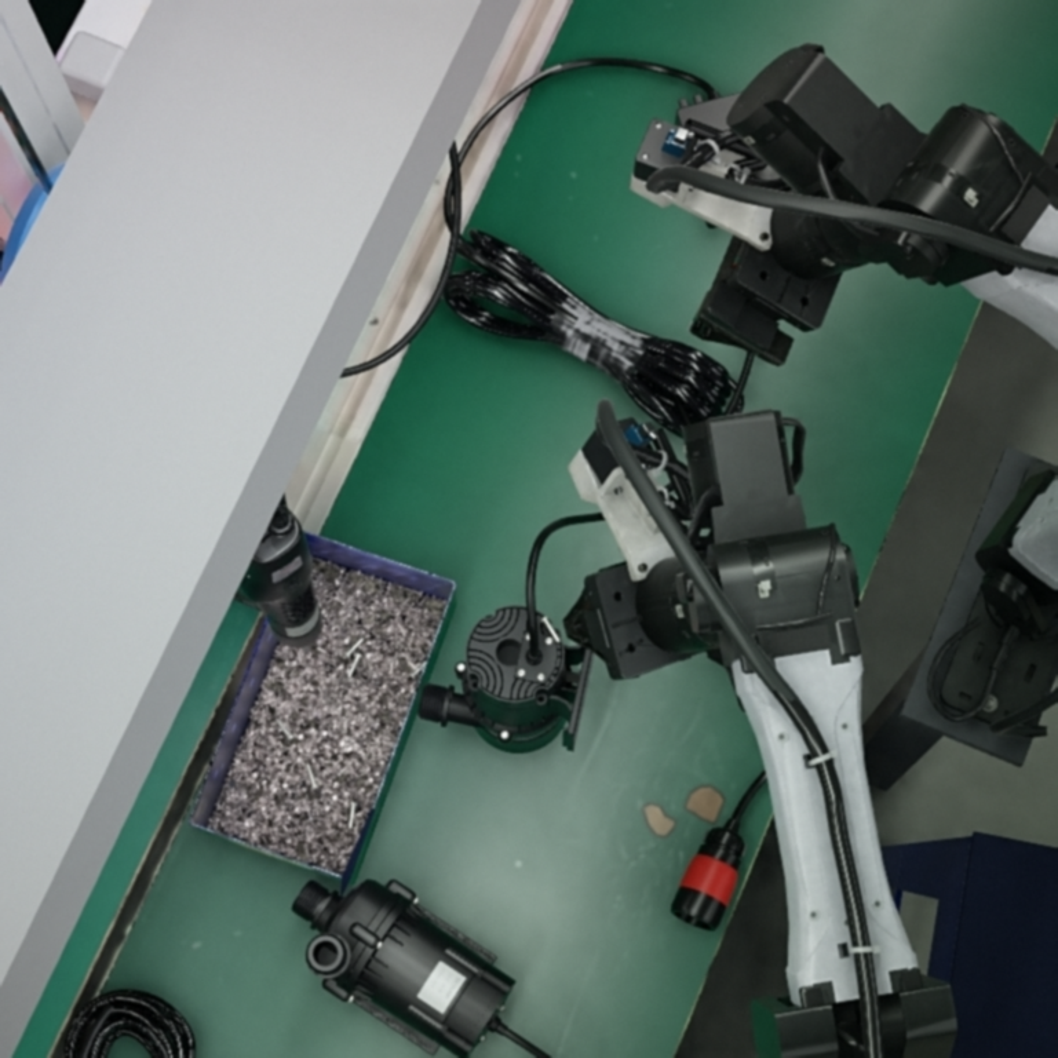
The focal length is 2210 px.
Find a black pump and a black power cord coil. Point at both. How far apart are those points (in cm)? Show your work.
Black pump: pixel (380, 952), depth ≈ 149.6 cm
Black power cord coil: pixel (141, 1011), depth ≈ 154.0 cm
Offset in the image plane ≈ 17.7 cm
Depth offset = 154.0 - 149.6 = 4.4 cm
Straight-line distance = √(offset in the image plane² + depth offset²) = √(17.7² + 4.4²) = 18.2 cm
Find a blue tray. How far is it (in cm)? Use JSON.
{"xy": [247, 699], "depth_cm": 159.5}
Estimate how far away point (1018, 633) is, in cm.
161.2
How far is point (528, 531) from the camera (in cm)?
165.7
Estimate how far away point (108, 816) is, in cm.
48.2
